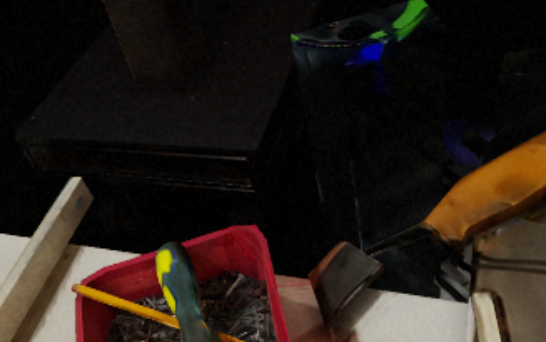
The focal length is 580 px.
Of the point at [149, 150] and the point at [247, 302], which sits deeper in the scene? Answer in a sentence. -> That would be the point at [149, 150].
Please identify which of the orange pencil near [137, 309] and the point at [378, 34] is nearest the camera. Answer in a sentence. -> The orange pencil near [137, 309] is in front.
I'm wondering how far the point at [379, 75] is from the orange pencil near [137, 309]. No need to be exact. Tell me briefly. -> Roughly 50 centimetres in a straight line.
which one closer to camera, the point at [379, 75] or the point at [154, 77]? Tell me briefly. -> Looks like the point at [379, 75].
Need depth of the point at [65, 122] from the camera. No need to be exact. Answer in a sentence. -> I'd say 126 centimetres.
